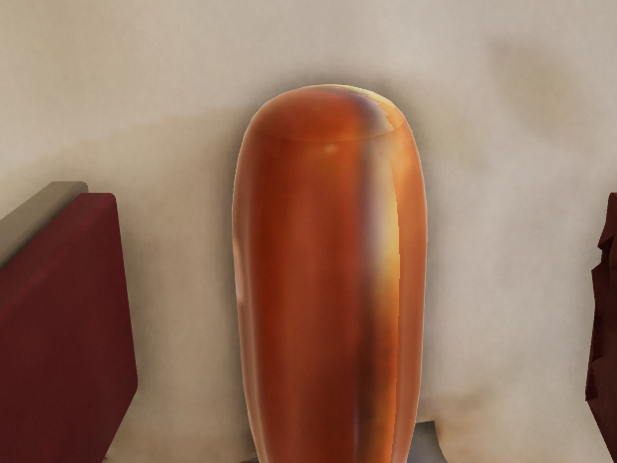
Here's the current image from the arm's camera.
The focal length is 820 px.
Distance of the orange handled screwdriver at <302, 254> from the lens? 7.4cm
I'm wondering how far the surface at <277, 233> is from the orange handled screwdriver at <302, 254>. 0.3cm
Tell me how far into the scene the surface at <403, 186> sits, measured from the camera. 7.5cm
